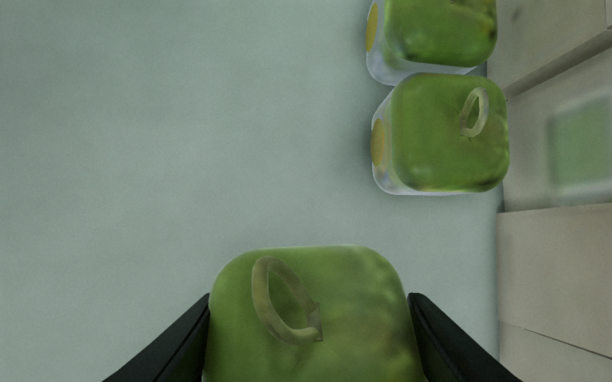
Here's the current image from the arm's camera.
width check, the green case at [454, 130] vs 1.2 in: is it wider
Yes
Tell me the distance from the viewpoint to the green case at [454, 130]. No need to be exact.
Approximately 6 in
